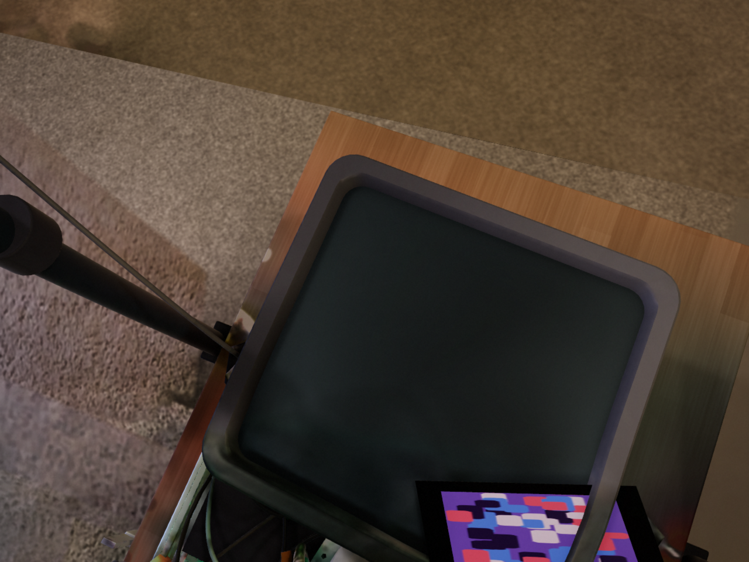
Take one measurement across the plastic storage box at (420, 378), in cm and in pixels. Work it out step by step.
True size ≈ 34.6 cm
Endpoints: (256, 317), (629, 457)
Size in the image = √((629 - 256)² + (457 - 317)²) = 398 px
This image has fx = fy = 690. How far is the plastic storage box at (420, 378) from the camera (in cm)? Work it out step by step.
Distance from the camera = focal length × true size / size in the image = 690 × 34.6 / 398 = 60.0 cm
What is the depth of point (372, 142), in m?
0.957
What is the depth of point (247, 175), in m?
1.743
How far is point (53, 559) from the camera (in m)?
1.531
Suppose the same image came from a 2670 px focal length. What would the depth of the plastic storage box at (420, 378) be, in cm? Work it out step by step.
Distance from the camera = focal length × true size / size in the image = 2670 × 34.6 / 398 = 232.1 cm
